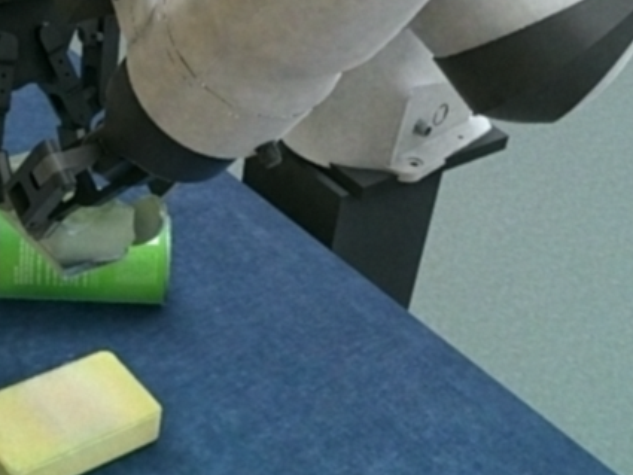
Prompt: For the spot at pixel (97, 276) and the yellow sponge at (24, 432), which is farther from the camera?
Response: the spot at pixel (97, 276)

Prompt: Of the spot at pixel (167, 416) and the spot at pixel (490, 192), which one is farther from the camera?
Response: the spot at pixel (490, 192)

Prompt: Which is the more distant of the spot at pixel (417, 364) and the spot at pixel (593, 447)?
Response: the spot at pixel (593, 447)

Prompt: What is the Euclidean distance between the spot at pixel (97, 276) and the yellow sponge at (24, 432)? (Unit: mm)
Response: about 156 millimeters

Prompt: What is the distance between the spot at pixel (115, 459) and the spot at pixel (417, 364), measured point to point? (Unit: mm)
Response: about 252 millimeters

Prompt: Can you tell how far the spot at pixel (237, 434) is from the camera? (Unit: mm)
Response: about 808 millimeters

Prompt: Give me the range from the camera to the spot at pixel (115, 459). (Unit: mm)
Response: about 768 millimeters

